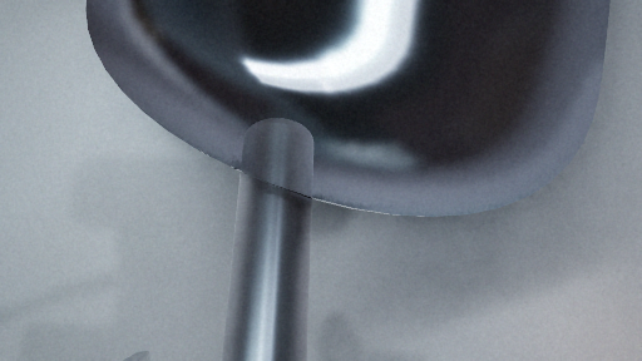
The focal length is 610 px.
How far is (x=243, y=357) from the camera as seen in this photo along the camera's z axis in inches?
4.52

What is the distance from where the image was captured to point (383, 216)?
0.180 metres

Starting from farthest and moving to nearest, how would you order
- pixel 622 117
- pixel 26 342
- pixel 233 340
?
pixel 26 342 > pixel 622 117 > pixel 233 340

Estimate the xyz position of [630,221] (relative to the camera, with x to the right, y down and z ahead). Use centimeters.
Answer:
(8.5, 1.1, 16.8)

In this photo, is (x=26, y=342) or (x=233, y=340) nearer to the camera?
(x=233, y=340)

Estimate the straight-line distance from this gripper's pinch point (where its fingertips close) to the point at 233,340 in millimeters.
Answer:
15

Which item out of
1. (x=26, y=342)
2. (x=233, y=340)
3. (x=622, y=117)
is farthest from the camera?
(x=26, y=342)

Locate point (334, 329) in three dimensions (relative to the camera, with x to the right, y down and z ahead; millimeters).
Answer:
(4, 43, 177)

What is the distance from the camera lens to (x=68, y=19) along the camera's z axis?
210 millimetres

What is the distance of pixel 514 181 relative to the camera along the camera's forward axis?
0.145 m

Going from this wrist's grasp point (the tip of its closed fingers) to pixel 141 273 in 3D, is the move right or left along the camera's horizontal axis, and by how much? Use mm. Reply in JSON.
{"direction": "left", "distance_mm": 48}

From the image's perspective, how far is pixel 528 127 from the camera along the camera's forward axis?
15.6 centimetres

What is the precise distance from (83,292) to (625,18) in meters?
0.183

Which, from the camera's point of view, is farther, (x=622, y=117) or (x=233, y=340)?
(x=622, y=117)

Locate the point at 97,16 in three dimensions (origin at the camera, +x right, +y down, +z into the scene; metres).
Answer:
(-0.058, -0.043, 0.159)

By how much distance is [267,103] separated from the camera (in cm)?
18.4

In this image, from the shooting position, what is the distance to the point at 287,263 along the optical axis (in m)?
0.125

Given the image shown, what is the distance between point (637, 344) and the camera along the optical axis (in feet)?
0.534

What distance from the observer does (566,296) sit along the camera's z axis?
0.550 ft

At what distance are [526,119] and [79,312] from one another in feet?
0.474

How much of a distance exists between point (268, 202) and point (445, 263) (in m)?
0.067

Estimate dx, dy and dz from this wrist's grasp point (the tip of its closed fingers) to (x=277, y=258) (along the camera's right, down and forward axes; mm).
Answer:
(-1, -22, 16)

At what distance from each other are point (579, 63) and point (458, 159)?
0.038 metres

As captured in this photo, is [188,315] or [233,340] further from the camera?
[188,315]

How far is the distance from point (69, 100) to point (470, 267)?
0.459 feet
